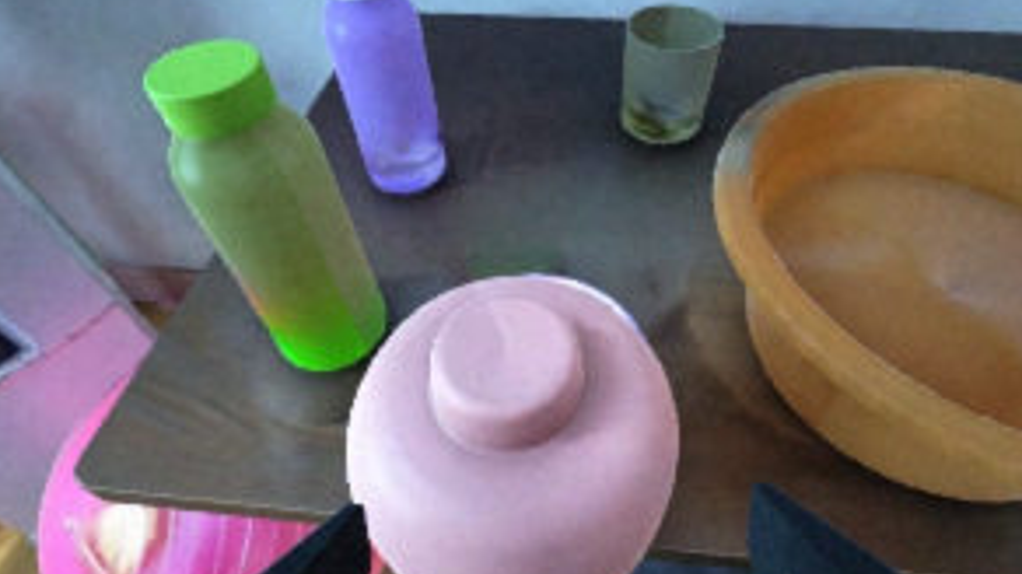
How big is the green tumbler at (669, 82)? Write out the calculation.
Physical span ≈ 12.6 cm
Opposite edges: (663, 143), (677, 3)
Apparent span = √((677 − 663)² + (143 − 3)²) = 141 px
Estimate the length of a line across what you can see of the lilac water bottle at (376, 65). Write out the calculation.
Physical span ≈ 6.6 cm
Opposite edges: (336, 76), (426, 53)
Apparent span = √((426 − 336)² + (76 − 53)²) = 93 px
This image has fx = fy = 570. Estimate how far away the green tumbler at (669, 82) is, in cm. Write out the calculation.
Depth = focal length × physical span ÷ apparent span = 570 × 12.6 ÷ 141 = 50.9 cm
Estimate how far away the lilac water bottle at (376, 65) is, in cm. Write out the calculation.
Depth = focal length × physical span ÷ apparent span = 570 × 6.6 ÷ 93 = 40.5 cm
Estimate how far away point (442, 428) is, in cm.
15.8
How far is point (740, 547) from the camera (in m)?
0.305
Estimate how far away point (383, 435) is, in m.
0.160
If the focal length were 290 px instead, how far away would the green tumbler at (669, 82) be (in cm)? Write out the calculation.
Depth = focal length × physical span ÷ apparent span = 290 × 12.6 ÷ 141 = 25.9 cm
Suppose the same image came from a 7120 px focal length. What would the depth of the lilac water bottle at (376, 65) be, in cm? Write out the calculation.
Depth = focal length × physical span ÷ apparent span = 7120 × 6.6 ÷ 93 = 505.3 cm
